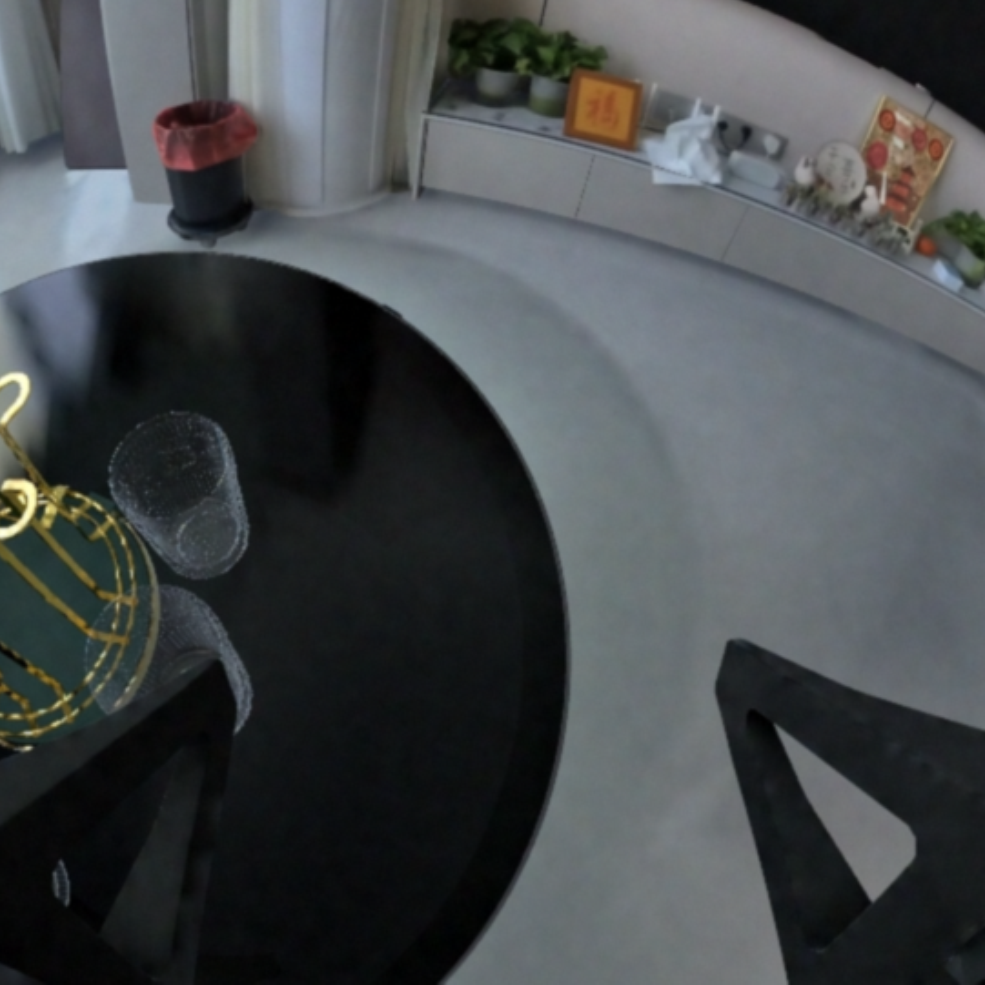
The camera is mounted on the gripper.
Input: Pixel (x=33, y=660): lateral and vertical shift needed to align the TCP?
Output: Left by 30.0 cm / down by 16.4 cm
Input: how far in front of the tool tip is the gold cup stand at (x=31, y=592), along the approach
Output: Roughly 19.9 cm
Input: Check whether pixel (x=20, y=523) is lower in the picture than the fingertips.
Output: No
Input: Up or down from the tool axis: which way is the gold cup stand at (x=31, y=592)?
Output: Down
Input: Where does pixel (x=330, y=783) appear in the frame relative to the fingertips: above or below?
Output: Below
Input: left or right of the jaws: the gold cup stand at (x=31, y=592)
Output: Left
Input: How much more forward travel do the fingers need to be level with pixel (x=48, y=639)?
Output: Roughly 17.3 cm
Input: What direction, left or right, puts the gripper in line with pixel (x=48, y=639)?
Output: Left
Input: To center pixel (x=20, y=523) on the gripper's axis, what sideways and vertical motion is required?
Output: Left by 19.7 cm / down by 2.3 cm
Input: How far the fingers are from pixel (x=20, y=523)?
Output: Roughly 22.2 cm
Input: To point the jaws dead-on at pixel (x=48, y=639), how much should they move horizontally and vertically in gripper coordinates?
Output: Left by 29.2 cm / down by 15.6 cm
